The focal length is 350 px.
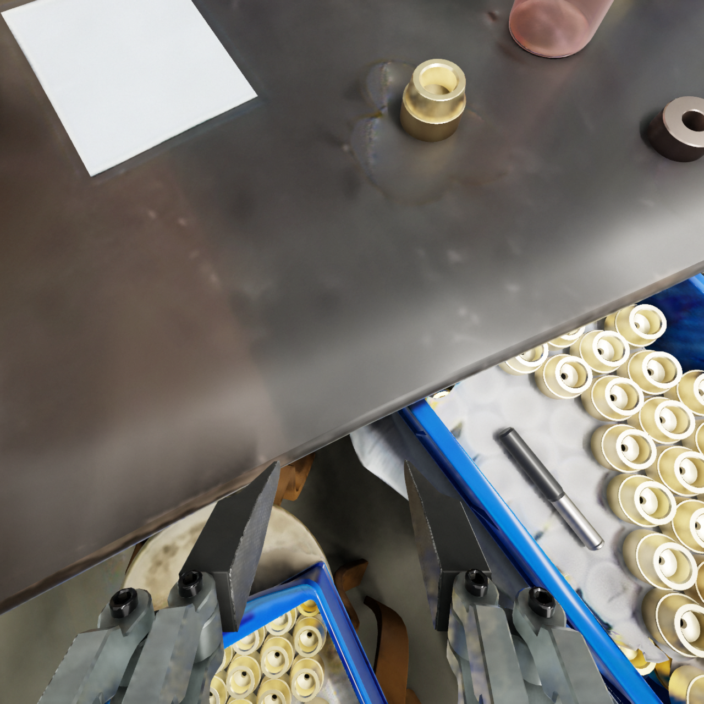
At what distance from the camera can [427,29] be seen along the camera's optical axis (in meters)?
0.258

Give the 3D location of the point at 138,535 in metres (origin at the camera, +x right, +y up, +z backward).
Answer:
(-0.107, -0.093, -0.177)

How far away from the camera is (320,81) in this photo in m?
0.246

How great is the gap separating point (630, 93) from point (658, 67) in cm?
3.4

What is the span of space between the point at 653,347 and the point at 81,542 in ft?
1.531

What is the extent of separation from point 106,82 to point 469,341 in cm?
30.2

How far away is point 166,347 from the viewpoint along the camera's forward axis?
0.655 feet

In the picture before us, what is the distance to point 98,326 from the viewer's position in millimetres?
203

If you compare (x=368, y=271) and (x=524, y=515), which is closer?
(x=368, y=271)

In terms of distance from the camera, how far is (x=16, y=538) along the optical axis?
6.92 inches

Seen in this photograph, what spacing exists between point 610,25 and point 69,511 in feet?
1.543

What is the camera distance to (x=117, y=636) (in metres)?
0.068

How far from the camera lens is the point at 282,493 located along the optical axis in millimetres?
523

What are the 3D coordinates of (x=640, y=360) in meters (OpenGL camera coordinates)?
(0.250, -0.007, -0.305)

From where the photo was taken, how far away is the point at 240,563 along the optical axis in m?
0.094

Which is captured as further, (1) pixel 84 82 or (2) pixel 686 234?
(1) pixel 84 82

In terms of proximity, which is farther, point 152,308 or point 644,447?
point 644,447
